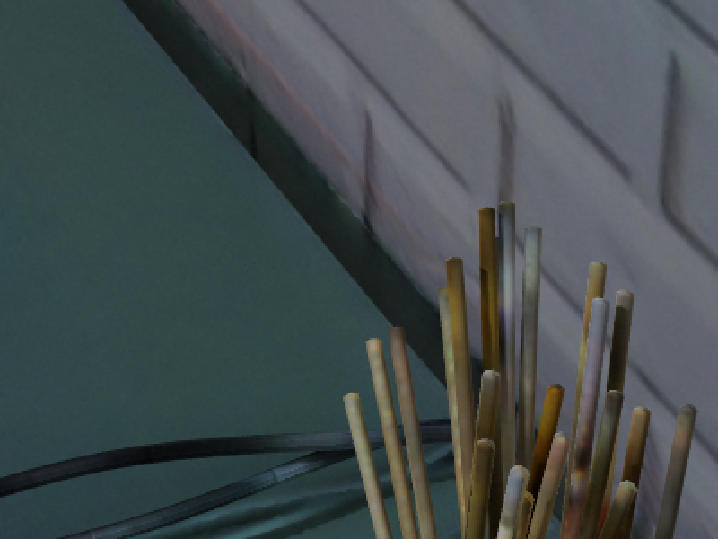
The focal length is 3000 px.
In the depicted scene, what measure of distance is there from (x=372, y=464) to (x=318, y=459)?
0.169 m

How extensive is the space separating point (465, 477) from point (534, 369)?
0.088 ft

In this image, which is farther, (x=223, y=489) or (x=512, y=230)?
(x=223, y=489)

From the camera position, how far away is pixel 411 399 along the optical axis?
0.638 meters

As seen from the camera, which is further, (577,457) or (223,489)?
(223,489)

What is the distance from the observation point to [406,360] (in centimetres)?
63.8

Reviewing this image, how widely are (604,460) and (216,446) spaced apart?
235 mm

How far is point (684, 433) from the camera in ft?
1.826

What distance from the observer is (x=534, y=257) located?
60.3 centimetres

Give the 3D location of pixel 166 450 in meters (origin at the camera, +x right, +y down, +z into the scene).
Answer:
(-0.051, 0.047, 0.786)

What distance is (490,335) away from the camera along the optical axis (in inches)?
23.72

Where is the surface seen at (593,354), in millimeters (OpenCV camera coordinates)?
(45, 16, 574)

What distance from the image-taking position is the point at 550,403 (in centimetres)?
55.8

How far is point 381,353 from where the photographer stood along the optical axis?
0.642 meters

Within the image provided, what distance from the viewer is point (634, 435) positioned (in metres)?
0.561

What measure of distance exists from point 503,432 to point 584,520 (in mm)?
37

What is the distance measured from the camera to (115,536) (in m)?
0.787

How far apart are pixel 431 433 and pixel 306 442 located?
42 mm

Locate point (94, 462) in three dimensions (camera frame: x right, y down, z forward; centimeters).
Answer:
(-6.9, 5.0, 78.0)

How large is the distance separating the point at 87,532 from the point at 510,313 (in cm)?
21.5
